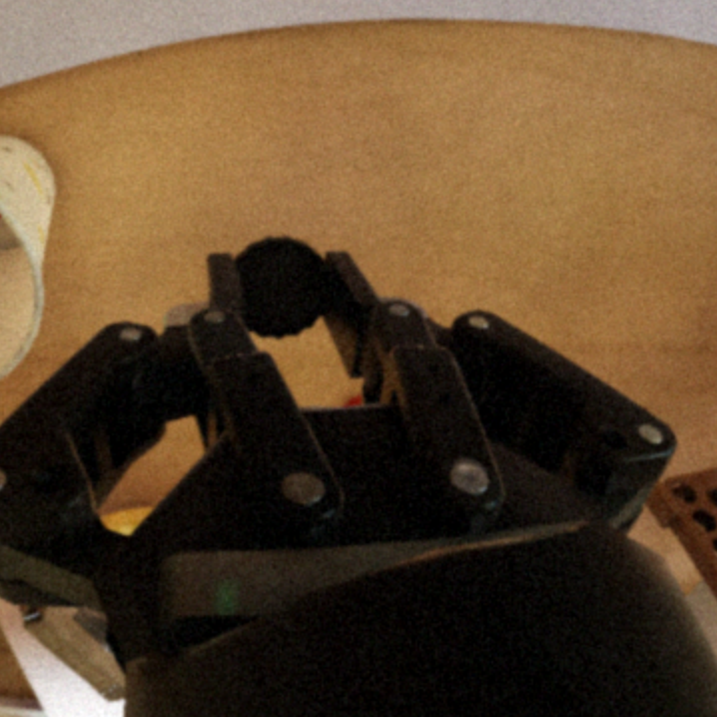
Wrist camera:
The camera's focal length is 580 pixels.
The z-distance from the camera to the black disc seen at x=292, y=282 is 6.6 inches.
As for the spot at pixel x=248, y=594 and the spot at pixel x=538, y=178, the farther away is the spot at pixel x=538, y=178.
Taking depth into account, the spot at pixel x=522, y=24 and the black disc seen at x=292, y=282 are 8.4 inches apart.
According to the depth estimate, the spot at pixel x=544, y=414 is 5.0 inches from the camera.
